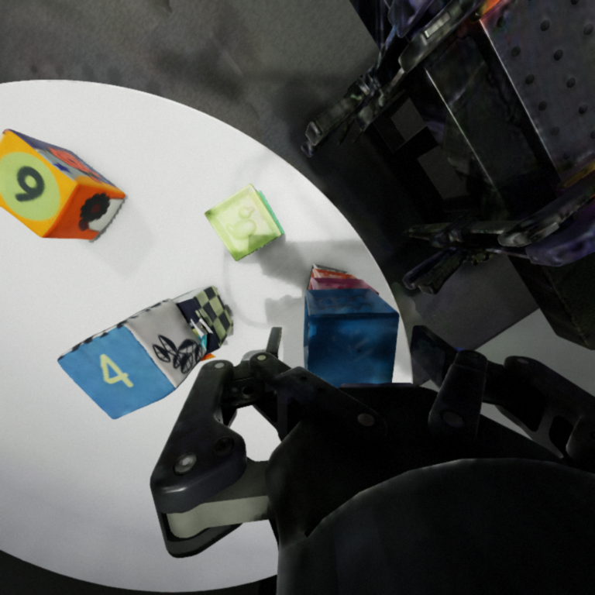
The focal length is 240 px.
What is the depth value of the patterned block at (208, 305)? ~312mm
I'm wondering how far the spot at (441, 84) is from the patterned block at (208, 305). ~334mm
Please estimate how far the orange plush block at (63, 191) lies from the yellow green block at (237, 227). ~188mm
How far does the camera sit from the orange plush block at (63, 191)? ~246mm
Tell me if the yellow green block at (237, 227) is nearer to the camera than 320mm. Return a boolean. true
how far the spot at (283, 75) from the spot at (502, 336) ~1444mm
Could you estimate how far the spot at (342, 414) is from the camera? ~72mm
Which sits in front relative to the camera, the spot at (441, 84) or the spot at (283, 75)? the spot at (441, 84)
